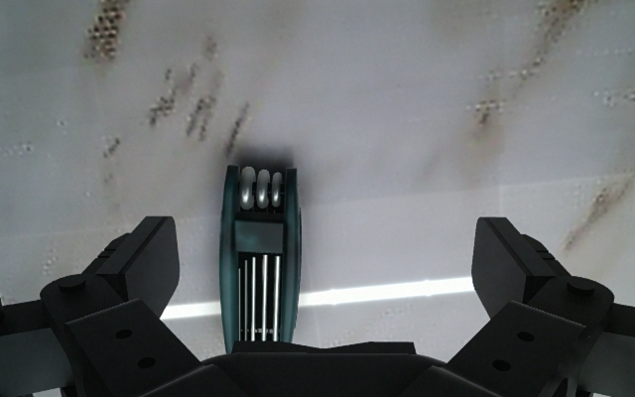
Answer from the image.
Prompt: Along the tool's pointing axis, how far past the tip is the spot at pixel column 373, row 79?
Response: 11.5 cm

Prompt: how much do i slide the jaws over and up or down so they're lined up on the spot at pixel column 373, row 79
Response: right by 2.3 cm / up by 3.3 cm

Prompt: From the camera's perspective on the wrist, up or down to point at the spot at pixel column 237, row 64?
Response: up

